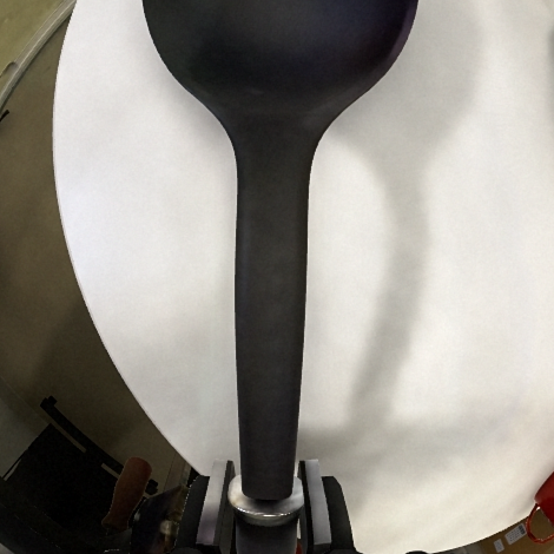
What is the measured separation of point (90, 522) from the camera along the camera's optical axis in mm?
447

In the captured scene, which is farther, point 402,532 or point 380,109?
point 402,532

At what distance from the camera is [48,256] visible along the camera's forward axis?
31.39 inches

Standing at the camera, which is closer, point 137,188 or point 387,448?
point 137,188

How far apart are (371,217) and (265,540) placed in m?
0.122

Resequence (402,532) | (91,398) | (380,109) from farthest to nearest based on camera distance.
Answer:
(91,398) → (402,532) → (380,109)

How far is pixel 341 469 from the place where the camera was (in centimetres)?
11.5

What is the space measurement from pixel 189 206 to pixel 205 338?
4.6 cm

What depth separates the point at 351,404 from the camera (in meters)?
0.107

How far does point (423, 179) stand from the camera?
0.291 ft

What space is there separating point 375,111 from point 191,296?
0.299ft

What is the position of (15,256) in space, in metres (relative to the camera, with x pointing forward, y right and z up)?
(0.788, -1.032, 0.078)

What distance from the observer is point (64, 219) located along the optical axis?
87 millimetres

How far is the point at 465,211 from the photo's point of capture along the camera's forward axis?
9.1 cm

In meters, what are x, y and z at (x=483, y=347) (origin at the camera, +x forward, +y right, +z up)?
(0.104, 0.095, -0.032)

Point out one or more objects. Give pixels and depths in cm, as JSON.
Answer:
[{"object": "black serving spoon", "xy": [289, 26], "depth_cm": 6.0}]

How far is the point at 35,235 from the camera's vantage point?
778mm

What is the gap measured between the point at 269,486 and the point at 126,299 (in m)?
0.079
